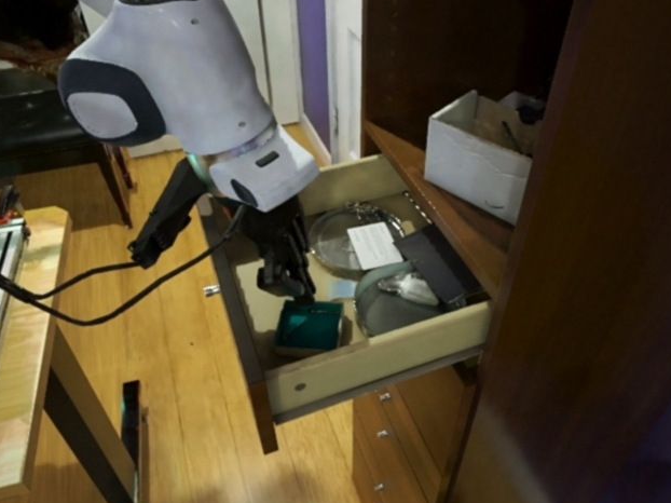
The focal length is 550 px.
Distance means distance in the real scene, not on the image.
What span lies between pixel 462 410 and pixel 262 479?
1041 mm

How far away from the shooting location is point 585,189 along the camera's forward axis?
0.431 m

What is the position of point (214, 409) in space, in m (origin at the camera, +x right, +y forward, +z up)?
(-0.361, 1.680, -0.472)

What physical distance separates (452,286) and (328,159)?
1.917 m

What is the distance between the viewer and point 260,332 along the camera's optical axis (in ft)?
2.114

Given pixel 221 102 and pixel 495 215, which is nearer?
pixel 221 102

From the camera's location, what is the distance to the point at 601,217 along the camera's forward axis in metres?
0.464

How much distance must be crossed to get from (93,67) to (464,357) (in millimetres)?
447

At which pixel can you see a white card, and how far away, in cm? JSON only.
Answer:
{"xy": [377, 254], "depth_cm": 71.2}

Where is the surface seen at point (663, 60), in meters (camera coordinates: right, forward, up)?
(0.224, 0.368, 0.130)

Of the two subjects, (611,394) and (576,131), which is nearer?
(576,131)

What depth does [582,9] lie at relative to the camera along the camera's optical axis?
327 millimetres

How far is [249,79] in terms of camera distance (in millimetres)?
461

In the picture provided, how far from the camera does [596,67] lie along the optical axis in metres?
0.352

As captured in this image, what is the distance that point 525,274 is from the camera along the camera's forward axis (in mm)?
482

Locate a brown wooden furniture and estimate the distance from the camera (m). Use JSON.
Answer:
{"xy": [408, 435], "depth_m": 0.869}

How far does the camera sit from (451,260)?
2.215ft

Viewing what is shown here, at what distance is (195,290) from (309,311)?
4.778 ft

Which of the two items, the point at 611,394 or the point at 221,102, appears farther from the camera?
the point at 611,394

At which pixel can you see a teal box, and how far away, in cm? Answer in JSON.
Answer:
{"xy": [312, 343], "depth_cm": 62.7}
